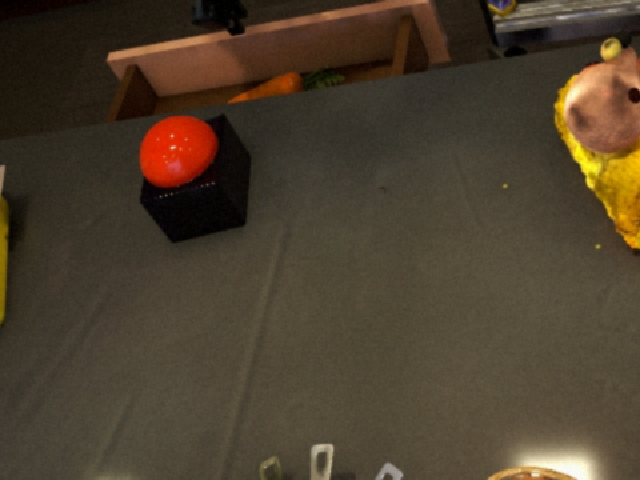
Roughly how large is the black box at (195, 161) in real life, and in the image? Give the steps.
Real span ≈ 13.2 cm
Edge pixels: (195, 118), (195, 237)
Span in the image = 237 − 118 = 119 px
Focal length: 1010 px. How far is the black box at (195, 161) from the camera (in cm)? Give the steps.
Distance = focal length × real span ÷ span in the image = 1010 × 13.2 ÷ 119 = 112.0 cm
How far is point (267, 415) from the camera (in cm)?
94.7
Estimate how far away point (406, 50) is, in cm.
129.9
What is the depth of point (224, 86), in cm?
149.5
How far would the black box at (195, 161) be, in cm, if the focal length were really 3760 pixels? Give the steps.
Distance = focal length × real span ÷ span in the image = 3760 × 13.2 ÷ 119 = 417.1 cm
